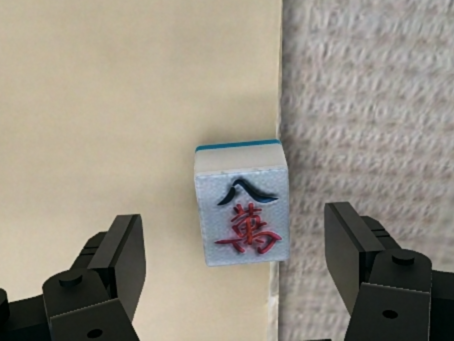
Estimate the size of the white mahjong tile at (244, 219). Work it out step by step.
Actual span ≈ 4.6 cm
Edges: (238, 142), (248, 263)
Span in pixels = √((248 - 238)² + (263 - 142)²) = 121 px
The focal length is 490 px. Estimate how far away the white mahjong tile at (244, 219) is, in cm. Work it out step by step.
Depth = focal length · actual span / span in pixels = 490 · 4.6 / 121 = 18.6 cm
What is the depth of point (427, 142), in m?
0.20
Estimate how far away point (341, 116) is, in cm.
19.3
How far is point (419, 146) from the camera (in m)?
0.20
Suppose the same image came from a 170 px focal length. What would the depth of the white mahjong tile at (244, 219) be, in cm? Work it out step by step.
Depth = focal length · actual span / span in pixels = 170 · 4.6 / 121 = 6.5 cm
